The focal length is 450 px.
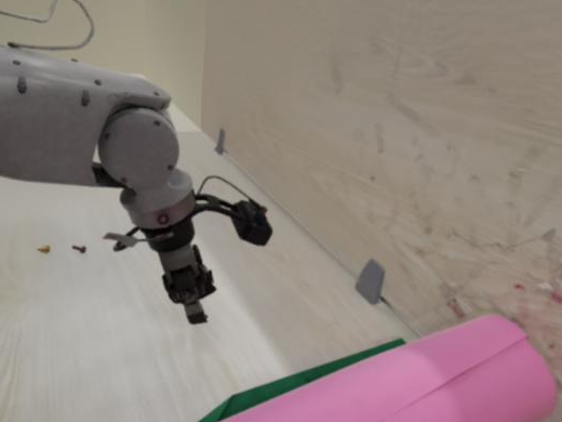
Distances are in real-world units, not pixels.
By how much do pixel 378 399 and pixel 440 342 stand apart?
4.37 inches

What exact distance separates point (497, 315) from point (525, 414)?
0.113m

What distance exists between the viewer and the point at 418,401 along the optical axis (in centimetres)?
38.6

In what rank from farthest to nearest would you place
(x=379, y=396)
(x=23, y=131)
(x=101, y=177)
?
1. (x=101, y=177)
2. (x=379, y=396)
3. (x=23, y=131)

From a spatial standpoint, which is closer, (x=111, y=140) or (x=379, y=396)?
(x=379, y=396)

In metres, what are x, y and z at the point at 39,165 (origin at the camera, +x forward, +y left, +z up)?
(0.364, 0.201, 0.038)

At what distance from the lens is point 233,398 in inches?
19.30

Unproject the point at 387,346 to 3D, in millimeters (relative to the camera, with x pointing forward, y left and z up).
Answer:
(605, -141, -180)

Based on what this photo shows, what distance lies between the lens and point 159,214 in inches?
18.55

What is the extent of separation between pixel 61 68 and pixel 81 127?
0.048 meters

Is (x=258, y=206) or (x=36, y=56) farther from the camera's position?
(x=258, y=206)

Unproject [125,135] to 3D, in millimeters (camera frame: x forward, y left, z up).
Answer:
(406, 142, 69)

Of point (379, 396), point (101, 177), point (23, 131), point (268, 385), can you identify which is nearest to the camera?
point (23, 131)

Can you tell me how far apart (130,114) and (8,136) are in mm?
103

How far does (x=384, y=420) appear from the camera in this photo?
1.190 feet

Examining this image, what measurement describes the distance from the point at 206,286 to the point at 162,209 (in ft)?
0.564

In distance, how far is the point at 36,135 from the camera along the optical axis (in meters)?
0.348

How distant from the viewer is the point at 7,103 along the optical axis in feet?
1.063

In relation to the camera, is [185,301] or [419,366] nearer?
[419,366]

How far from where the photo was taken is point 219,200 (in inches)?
21.82

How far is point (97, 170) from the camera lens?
1.459ft

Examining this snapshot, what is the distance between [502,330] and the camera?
0.485 meters

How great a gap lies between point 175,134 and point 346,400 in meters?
0.280
